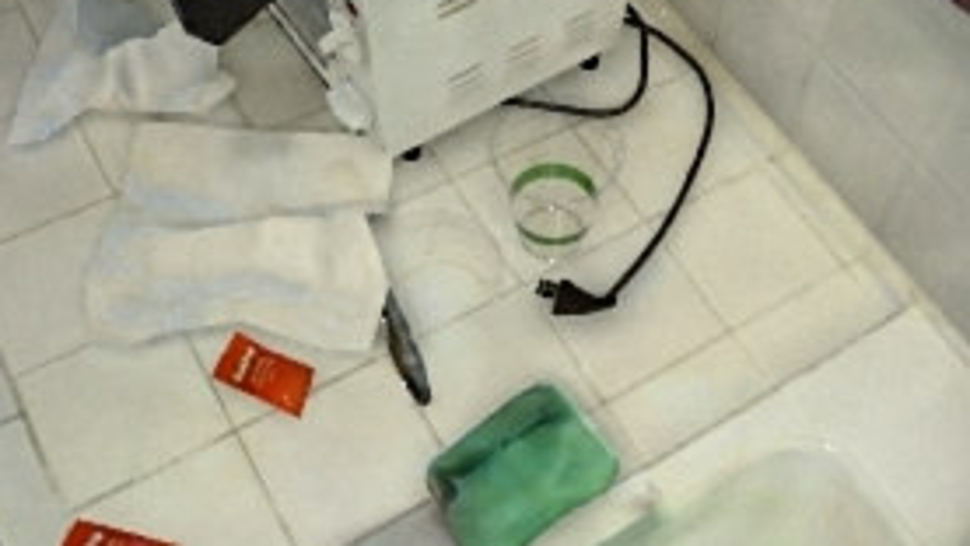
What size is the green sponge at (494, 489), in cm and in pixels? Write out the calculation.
Real size ≈ 11.9 cm
Edge pixels: (444, 527), (589, 420)
Size in the image = √((589 − 444)² + (527 − 420)²) = 180 px
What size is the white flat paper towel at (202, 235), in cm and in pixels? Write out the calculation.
Real size ≈ 19.6 cm
Edge pixels: (109, 233), (374, 241)
Size in the image = √((374 − 109)² + (241 − 233)²) = 265 px
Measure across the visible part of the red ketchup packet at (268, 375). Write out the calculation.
Real size ≈ 6.7 cm
Edge pixels: (222, 353), (307, 394)
Size in the image = √((307 − 222)² + (394 − 353)²) = 94 px
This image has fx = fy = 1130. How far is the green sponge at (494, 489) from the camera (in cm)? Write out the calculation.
Distance = focal length × real size / size in the image = 1130 × 11.9 / 180 = 74.7 cm
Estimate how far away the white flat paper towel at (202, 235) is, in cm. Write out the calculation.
Distance = focal length × real size / size in the image = 1130 × 19.6 / 265 = 83.6 cm
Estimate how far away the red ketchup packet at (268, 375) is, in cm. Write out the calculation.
Distance = focal length × real size / size in the image = 1130 × 6.7 / 94 = 80.5 cm
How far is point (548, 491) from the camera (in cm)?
73.8
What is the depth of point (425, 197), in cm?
87.4
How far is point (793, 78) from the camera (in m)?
0.879
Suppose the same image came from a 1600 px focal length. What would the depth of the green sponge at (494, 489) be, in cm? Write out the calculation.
Distance = focal length × real size / size in the image = 1600 × 11.9 / 180 = 105.8 cm
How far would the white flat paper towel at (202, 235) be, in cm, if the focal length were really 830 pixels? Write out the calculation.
Distance = focal length × real size / size in the image = 830 × 19.6 / 265 = 61.4 cm
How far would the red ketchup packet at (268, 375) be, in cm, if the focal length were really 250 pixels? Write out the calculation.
Distance = focal length × real size / size in the image = 250 × 6.7 / 94 = 17.8 cm
